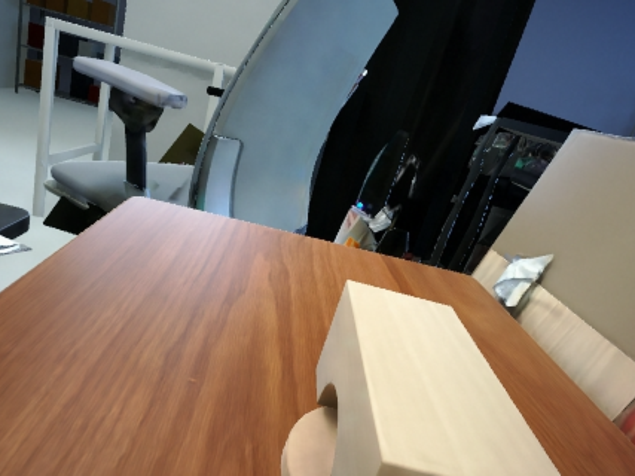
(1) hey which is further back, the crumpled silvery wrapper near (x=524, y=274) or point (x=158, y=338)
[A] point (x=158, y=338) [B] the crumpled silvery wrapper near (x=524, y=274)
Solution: B
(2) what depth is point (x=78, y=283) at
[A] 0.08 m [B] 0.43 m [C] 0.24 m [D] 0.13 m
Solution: C
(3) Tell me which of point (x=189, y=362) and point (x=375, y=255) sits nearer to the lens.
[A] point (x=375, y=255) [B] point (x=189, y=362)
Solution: B
